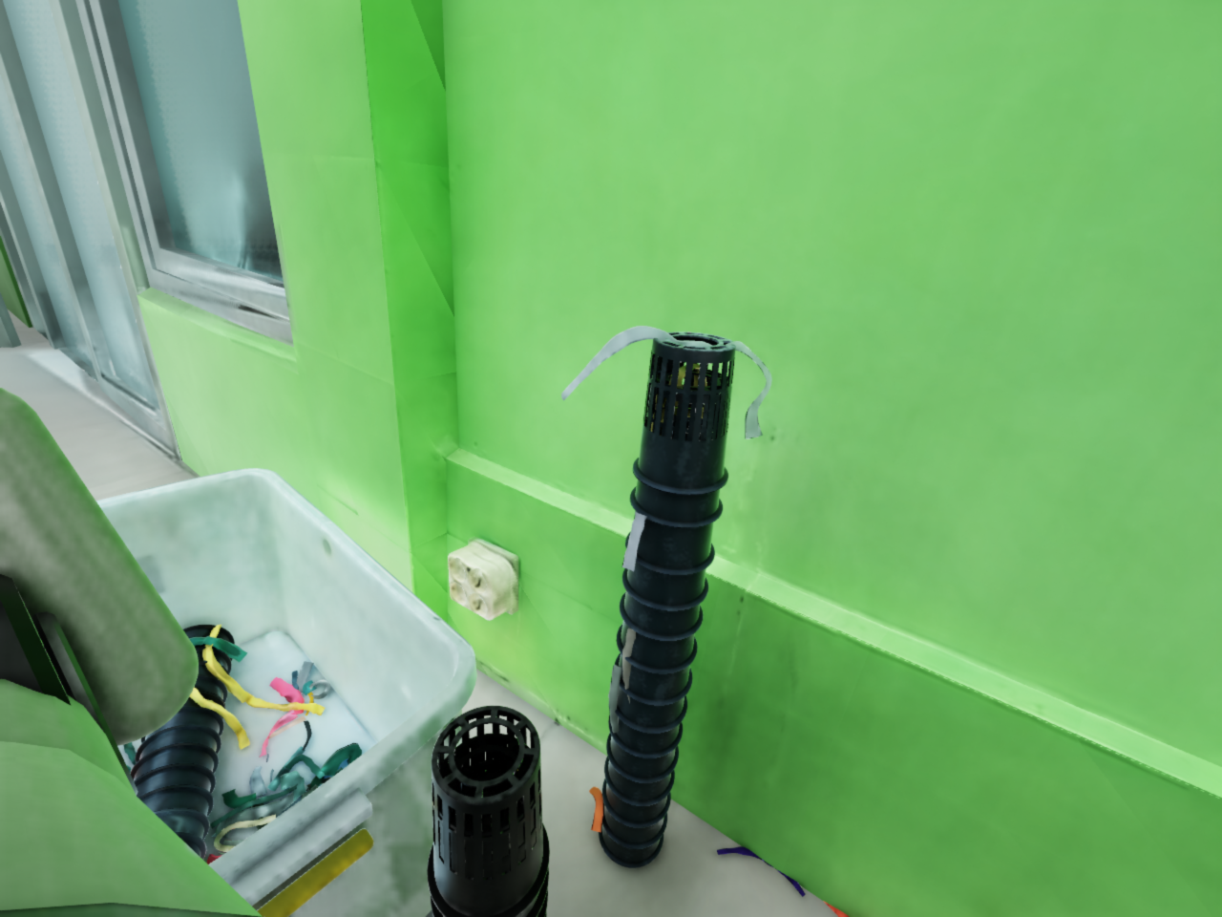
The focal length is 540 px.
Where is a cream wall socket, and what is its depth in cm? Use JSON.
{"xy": [493, 570], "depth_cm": 70.4}
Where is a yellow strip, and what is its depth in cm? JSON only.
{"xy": [234, 690], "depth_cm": 73.3}
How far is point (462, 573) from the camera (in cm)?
74.7
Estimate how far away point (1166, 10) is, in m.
0.306
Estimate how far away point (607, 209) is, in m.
0.533
